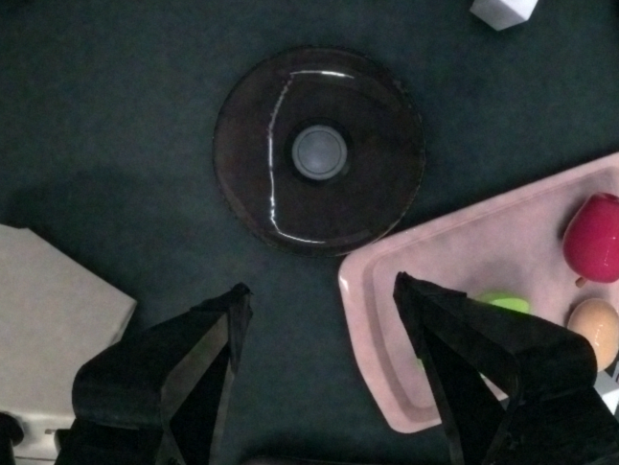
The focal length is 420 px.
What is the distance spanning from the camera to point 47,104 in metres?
0.21

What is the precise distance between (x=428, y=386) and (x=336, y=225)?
5.47 inches

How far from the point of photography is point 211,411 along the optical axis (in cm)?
10.6

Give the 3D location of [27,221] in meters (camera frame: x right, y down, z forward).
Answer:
(-0.183, -0.005, 0.226)

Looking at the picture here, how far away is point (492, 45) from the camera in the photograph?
205 millimetres

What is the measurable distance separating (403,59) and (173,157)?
137 mm

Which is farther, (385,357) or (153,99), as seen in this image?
(385,357)

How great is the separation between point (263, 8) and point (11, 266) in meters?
0.20

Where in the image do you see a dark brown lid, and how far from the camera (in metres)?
[321, 189], 0.209 metres

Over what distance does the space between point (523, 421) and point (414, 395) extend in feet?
0.71

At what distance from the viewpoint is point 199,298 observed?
0.24 m

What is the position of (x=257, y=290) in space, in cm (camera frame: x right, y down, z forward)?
(-3.1, 3.4, 24.2)

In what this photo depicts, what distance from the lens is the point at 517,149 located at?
0.22 metres

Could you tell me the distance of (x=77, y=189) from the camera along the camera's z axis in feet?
0.73

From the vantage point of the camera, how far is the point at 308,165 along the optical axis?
0.19 meters

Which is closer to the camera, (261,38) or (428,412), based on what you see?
(261,38)

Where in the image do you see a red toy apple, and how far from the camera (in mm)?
(607, 246), 187 mm

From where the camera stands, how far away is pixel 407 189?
0.688ft

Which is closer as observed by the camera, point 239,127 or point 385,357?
point 239,127
